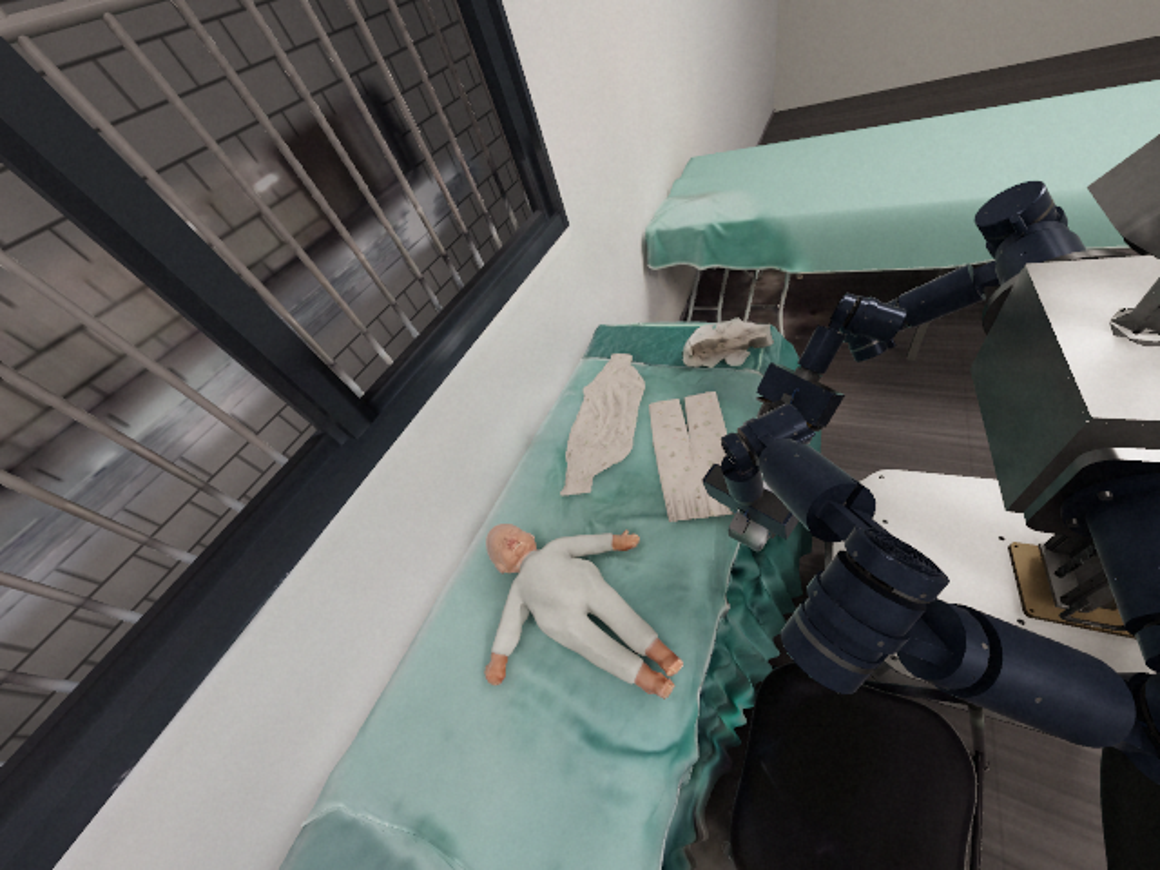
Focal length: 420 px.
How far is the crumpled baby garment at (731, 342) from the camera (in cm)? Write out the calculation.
Real size ≈ 28.5 cm
Endpoints: (681, 354), (771, 334)
Apparent size = √((771 − 681)² + (354 − 334)²) = 92 px
Depth = focal length × real size / apparent size = 420 × 28.5 / 92 = 130.1 cm
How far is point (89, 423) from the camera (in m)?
0.66
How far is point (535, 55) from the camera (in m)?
1.08
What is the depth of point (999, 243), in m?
0.77
